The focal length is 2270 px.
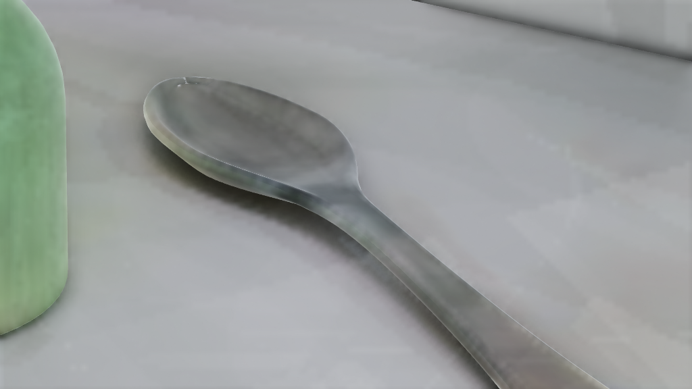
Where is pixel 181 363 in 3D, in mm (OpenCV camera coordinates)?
(-25, 26, 346)

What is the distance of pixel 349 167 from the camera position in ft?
1.35

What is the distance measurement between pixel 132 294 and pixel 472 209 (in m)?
0.08

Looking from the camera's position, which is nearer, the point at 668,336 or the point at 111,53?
the point at 668,336

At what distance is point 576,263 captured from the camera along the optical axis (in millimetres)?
403

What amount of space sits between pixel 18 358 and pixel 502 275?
94mm

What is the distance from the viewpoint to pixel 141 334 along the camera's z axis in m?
0.35

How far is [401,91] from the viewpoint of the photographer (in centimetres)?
47.3

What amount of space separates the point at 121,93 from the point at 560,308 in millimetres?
110

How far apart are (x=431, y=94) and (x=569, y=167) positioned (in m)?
0.04

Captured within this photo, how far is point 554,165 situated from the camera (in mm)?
446

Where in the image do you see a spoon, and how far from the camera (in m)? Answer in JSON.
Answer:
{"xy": [267, 150], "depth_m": 0.424}

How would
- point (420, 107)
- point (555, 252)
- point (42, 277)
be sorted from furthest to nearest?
point (420, 107), point (555, 252), point (42, 277)

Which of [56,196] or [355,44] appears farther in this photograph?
[355,44]

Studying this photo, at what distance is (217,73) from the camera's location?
0.47 m

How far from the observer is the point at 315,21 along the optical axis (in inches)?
19.96

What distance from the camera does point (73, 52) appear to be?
18.36 inches

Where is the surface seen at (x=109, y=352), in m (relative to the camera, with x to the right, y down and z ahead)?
(-0.036, 0.024, 0.346)
